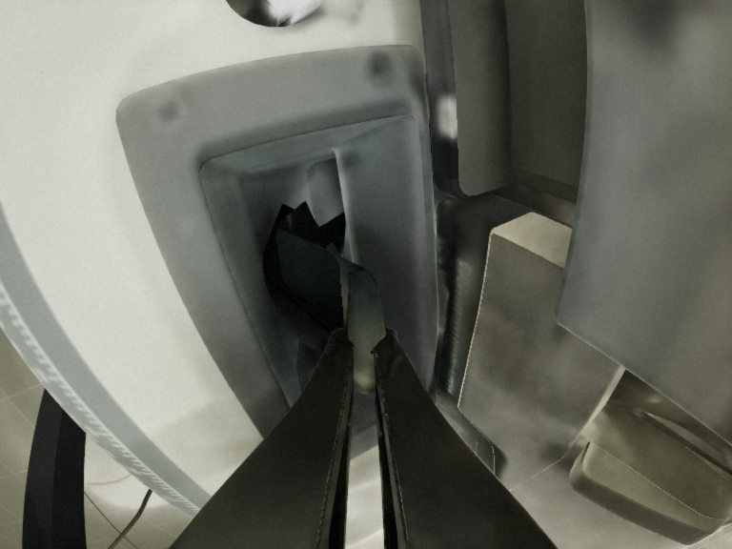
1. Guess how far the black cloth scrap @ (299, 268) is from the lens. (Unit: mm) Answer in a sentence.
The black cloth scrap @ (299, 268) is at a depth of 107 mm.
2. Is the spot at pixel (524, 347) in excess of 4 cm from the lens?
yes
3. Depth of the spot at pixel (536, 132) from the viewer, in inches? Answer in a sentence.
The camera is separated from the spot at pixel (536, 132) by 3.0 in.
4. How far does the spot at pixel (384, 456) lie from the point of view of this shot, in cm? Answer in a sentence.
Along the camera's viewing axis, the spot at pixel (384, 456) is 7.5 cm out.
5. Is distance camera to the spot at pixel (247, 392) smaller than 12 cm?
yes
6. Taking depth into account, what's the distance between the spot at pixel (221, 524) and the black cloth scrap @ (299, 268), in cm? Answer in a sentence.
The estimated distance from the black cloth scrap @ (299, 268) to the spot at pixel (221, 524) is 8.3 cm.
